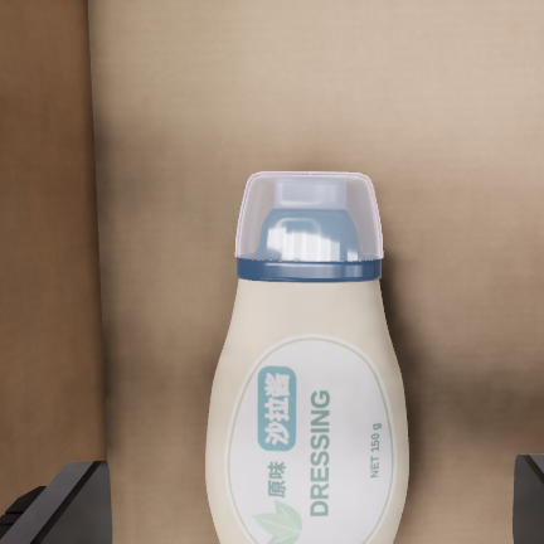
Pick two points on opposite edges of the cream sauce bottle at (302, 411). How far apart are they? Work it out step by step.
True size ≈ 6.9 cm
Opposite edges: (209, 411), (406, 411)
Size in pixels = 406 − 209 = 197 px
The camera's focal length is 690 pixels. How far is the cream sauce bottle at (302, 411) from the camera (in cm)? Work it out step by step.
Distance = focal length × true size ÷ size in pixels = 690 × 6.9 ÷ 197 = 24.2 cm
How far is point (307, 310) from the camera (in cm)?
23.0
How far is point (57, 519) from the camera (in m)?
0.113
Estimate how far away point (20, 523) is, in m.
0.112
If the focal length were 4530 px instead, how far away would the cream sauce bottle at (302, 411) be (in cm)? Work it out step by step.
Distance = focal length × true size ÷ size in pixels = 4530 × 6.9 ÷ 197 = 158.7 cm
